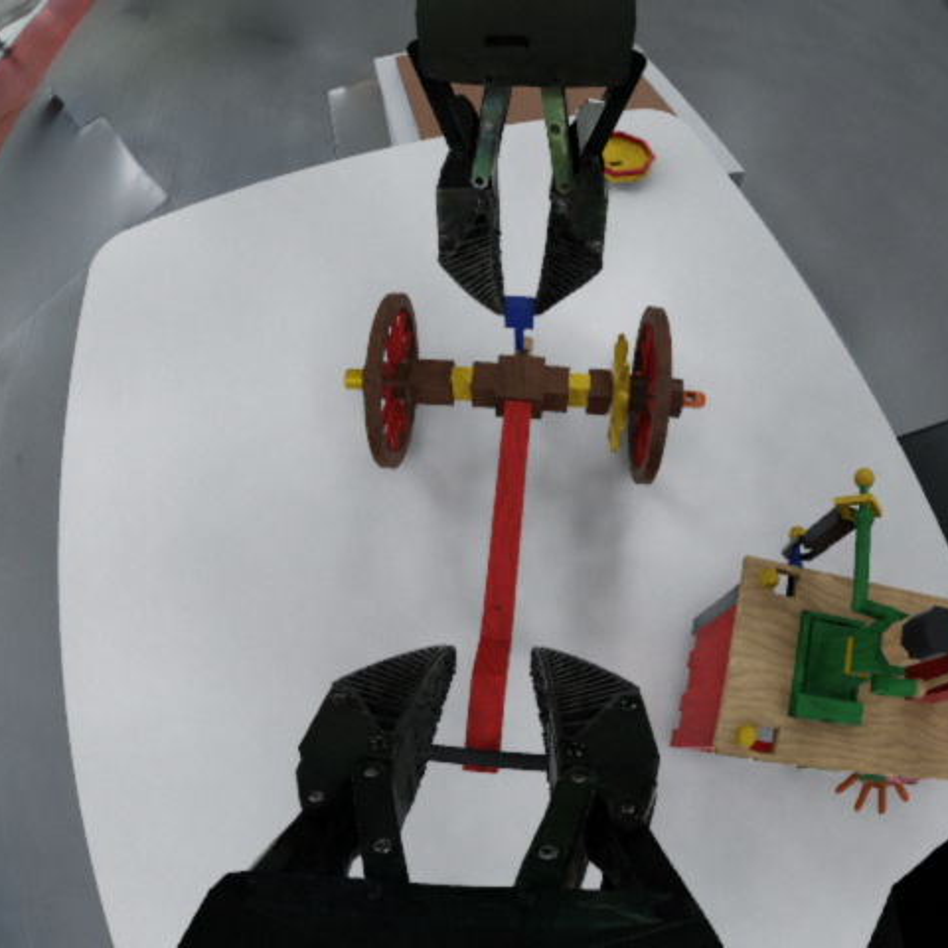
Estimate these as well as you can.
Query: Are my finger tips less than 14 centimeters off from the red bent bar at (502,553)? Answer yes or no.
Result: Yes.
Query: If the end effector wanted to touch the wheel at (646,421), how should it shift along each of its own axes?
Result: Right by 7.7 centimeters, up by 6.8 centimeters, forward by 13.2 centimeters.
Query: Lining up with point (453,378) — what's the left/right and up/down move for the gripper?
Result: Left by 2.8 centimeters, up by 9.1 centimeters.
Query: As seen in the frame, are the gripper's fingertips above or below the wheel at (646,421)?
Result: Below.
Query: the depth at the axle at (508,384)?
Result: About 33.1 centimeters.
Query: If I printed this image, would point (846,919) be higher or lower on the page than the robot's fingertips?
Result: Lower.
